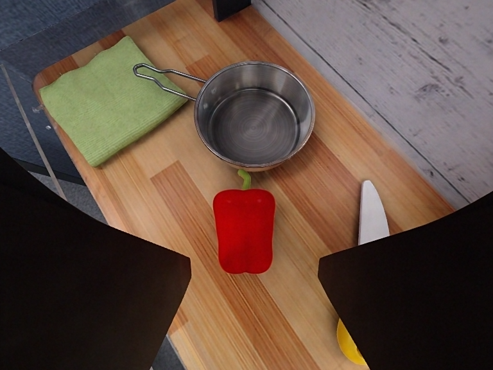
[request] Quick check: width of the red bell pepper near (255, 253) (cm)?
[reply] 3.9 cm.
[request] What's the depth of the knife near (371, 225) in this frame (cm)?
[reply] 15.0 cm.
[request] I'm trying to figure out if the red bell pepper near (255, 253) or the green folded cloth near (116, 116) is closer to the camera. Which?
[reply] The red bell pepper.
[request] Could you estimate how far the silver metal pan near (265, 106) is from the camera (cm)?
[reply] 18.2 cm.
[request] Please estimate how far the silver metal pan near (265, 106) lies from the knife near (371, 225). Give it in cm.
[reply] 14.3 cm.
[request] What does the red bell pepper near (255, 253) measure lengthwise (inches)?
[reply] 2.8 in.
